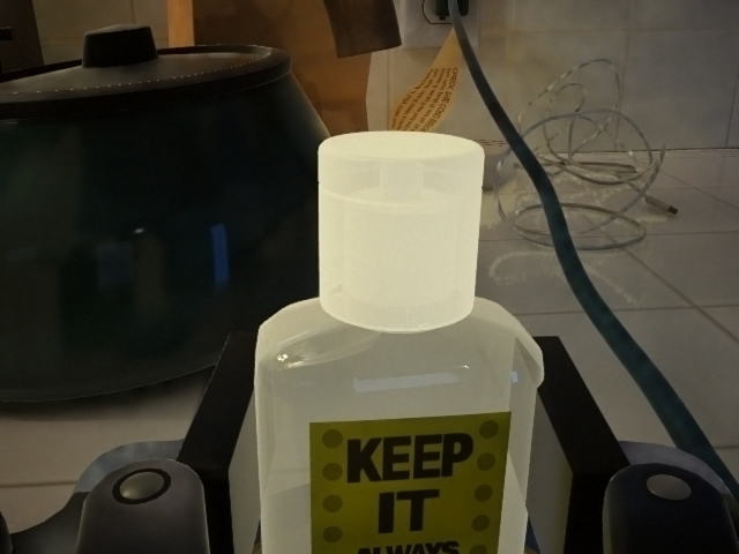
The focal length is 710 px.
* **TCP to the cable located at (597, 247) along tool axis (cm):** 29
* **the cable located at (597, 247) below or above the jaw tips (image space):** above
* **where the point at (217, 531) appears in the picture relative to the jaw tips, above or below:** below
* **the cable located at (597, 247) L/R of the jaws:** right
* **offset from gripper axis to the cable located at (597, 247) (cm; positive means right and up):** [13, -7]
